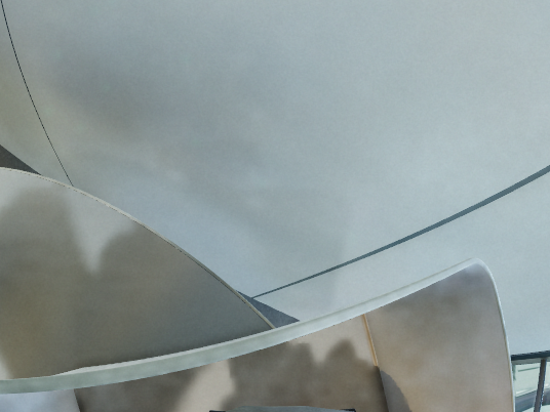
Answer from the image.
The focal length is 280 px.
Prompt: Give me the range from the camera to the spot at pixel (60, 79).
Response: 0.454 metres

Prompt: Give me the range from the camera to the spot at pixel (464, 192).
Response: 0.342 metres

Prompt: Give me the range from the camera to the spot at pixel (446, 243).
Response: 0.446 metres

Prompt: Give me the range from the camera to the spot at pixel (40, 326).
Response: 0.167 metres

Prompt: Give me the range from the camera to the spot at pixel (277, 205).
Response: 0.562 metres

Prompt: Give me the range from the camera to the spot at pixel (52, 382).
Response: 0.053 metres

